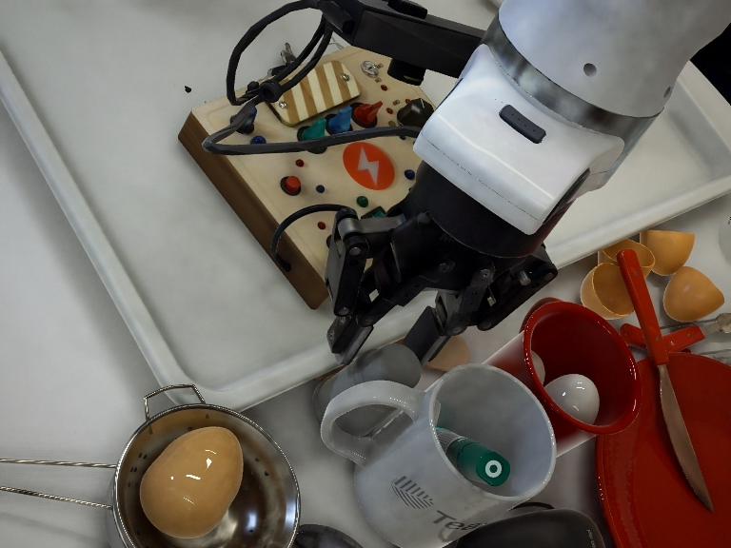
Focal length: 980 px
Depth of the point at 624,156 from the viewer? Report lengths in cm. Leave out the unit.
45.2
Can you tell how far the white mug at 437,503 is from the camera? Report lengths in cm. Leave out the unit.
53.6
Tell me the distance from the viewpoint to the brown egg at 204,459. Report lengths in cm. Leave out the unit.
49.7
Using depth, how far is the point at 606,264 from the red-handled spoon at 678,342? Report lengths in cm. Leave out the unit.
8.6
Give me the depth of the red-handled spoon at 678,342. Report lengths in cm. Leave out the unit.
77.8
